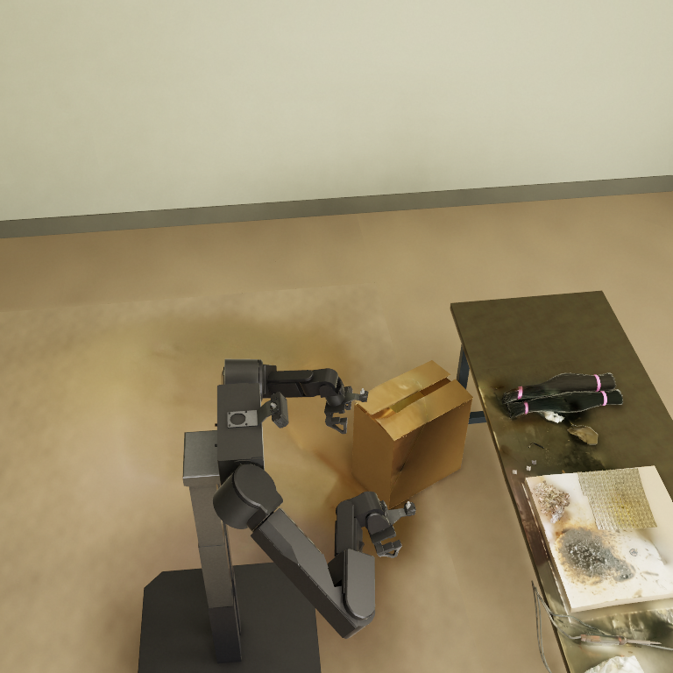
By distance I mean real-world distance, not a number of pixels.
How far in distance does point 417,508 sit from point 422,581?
1.146 ft

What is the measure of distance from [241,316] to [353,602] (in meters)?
2.720

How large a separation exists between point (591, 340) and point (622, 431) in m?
0.458

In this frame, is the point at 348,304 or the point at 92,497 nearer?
the point at 92,497

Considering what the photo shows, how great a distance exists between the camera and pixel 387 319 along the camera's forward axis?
4516mm

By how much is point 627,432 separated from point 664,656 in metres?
0.806

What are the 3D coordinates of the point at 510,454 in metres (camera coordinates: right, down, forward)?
(0.574, 0.389, 2.801)

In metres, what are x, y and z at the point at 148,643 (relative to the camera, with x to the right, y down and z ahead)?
(-0.640, 1.047, 2.894)

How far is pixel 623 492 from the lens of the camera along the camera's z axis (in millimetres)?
2655

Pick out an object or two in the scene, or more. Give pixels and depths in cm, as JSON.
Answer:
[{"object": "brown cardboard box", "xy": [433, 423], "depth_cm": 340.3}, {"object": "white scorched board", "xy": [616, 577], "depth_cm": 243.5}]

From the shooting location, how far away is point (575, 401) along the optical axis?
114.35 inches

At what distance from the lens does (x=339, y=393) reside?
2.592 metres

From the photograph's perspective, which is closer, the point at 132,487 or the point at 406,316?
the point at 132,487

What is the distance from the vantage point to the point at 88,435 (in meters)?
3.891

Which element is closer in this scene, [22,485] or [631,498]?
[631,498]

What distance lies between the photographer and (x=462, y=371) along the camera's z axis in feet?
11.549

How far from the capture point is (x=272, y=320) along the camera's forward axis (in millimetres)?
4501

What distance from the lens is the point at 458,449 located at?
3.656m
